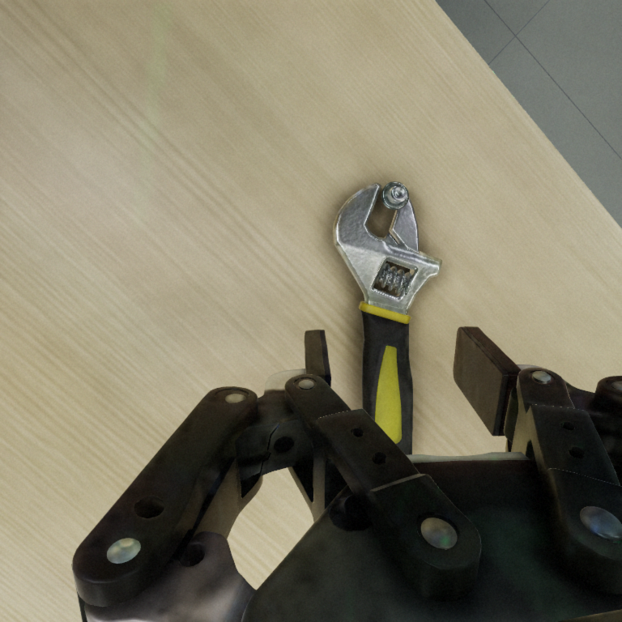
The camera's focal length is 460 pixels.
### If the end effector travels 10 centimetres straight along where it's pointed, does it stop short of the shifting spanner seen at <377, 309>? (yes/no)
no

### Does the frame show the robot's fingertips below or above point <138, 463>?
above

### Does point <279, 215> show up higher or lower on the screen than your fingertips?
higher

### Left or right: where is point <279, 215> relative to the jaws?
left

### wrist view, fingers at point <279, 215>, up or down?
up

